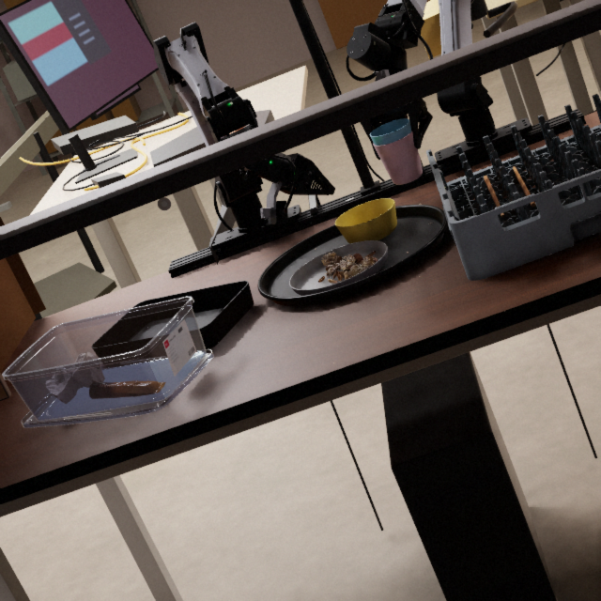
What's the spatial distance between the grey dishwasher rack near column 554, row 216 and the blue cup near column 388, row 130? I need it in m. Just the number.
0.46
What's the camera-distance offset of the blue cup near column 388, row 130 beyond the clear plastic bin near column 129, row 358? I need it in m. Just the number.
0.31
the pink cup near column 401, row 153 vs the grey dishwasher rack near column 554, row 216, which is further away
pink cup
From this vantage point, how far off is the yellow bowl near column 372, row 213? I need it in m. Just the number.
2.37
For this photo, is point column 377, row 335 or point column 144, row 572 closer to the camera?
point column 377, row 335
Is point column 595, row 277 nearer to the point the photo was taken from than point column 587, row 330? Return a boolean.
true
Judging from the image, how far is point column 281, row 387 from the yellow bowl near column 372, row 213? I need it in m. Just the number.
0.61
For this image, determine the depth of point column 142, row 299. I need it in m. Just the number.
2.54
